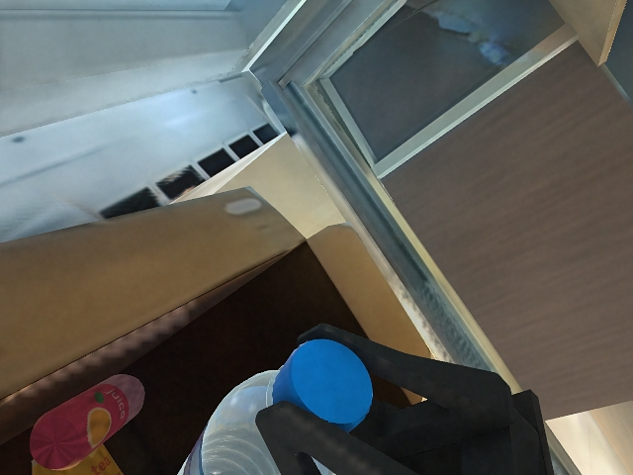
Question: Quick one: depth of the pink drink can near (92,419)?
A. 80 centimetres
B. 174 centimetres
C. 37 centimetres
Answer: C

Question: Could you work out the distance between the pink drink can near (92,419) and point (520,472)?
A. 74 centimetres
B. 37 centimetres
C. 149 centimetres
Answer: B

Question: Between point (90,328) and point (373,369), what's the distance?
A. 8 centimetres
B. 12 centimetres
Answer: B

Question: From point (95,231), how far is point (266,104)?
A. 14 centimetres
B. 30 centimetres
C. 62 centimetres
Answer: B

Question: Farther one, point (333,24) or point (95,231)?
A. point (333,24)
B. point (95,231)
Answer: A

Question: ok so point (266,104) and point (56,332), which one is further away from the camera in this shot
A. point (56,332)
B. point (266,104)
Answer: B

